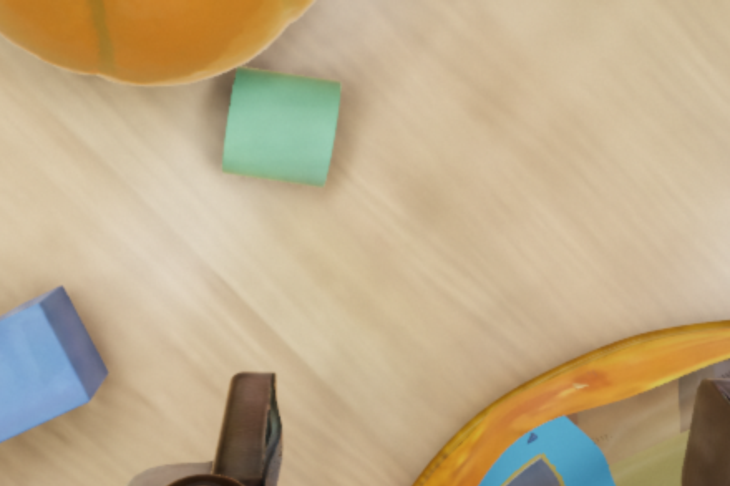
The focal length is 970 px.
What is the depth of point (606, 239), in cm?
35.2
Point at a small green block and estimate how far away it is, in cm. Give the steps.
Pixel: (302, 113)
Opposite edges: (227, 119), (335, 135)
Apparent size = sqrt((335 - 227)^2 + (135 - 119)^2) = 109 px
True size: about 3.6 cm
Distance from the camera = focal length * true size / apparent size = 970 * 3.6 / 109 = 32.0 cm
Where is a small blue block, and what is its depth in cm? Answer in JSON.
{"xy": [34, 365], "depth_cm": 32.3}
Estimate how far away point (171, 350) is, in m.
0.361
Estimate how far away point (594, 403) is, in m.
0.332
